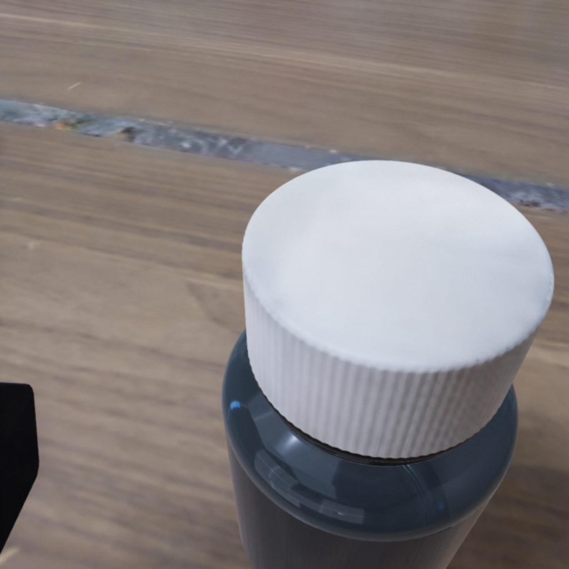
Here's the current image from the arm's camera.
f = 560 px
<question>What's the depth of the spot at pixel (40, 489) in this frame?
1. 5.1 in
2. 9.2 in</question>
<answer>1</answer>
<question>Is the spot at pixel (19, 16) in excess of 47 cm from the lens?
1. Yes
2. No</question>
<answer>2</answer>
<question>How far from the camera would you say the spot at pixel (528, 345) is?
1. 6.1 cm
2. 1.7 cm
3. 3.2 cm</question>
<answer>1</answer>
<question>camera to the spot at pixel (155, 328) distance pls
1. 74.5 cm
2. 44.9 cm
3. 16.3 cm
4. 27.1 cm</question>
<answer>3</answer>
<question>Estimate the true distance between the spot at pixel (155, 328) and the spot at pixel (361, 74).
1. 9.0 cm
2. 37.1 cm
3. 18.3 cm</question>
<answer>3</answer>
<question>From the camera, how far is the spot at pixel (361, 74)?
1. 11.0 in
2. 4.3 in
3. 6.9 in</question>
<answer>1</answer>
